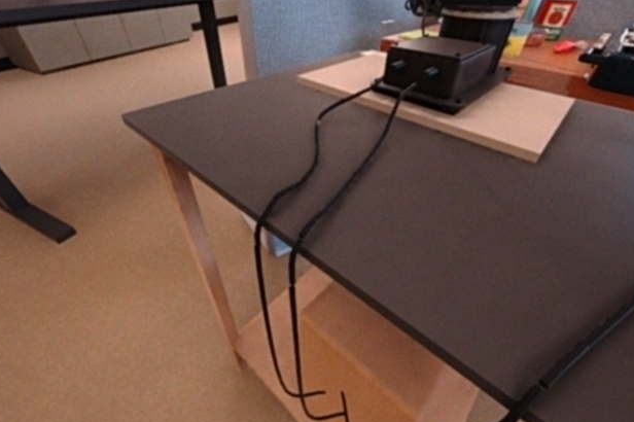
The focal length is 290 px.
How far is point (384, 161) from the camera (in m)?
0.271
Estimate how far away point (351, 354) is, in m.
0.327
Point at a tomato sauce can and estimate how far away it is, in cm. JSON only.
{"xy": [556, 14], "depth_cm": 66.1}
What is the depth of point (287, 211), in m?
0.213
